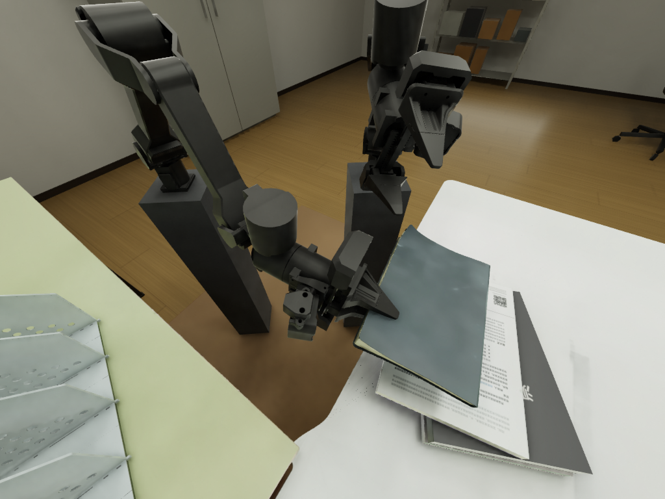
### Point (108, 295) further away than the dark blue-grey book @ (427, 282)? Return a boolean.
True

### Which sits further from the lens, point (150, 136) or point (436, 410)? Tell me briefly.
Point (150, 136) is farther.

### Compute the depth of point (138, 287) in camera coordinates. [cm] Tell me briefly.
Close to 132.8 cm.

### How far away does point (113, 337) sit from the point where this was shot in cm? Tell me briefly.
Maybe 42.5 cm.

